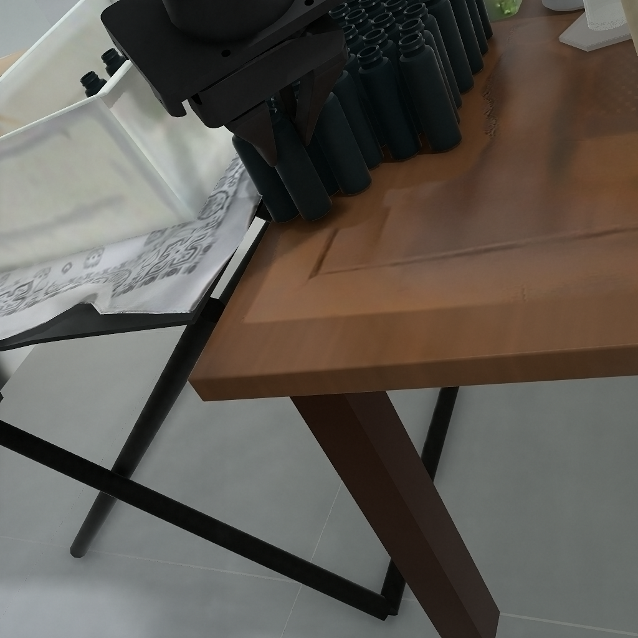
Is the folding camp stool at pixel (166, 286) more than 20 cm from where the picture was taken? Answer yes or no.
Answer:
yes
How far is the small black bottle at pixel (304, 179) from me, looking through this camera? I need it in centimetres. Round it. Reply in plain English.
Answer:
It's roughly 41 cm from the lens.
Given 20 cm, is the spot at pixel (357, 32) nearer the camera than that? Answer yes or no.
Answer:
no
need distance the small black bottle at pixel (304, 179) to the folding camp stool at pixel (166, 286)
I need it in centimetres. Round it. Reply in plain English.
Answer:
Just about 9 cm.
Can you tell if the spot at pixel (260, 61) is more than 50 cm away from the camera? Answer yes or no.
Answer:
no
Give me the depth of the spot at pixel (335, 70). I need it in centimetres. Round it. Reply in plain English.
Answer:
34 cm from the camera.
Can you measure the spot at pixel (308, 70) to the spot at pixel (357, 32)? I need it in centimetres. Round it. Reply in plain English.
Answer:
About 14 cm.
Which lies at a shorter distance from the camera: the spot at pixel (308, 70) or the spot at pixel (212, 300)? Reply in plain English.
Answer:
The spot at pixel (308, 70), by the look of it.
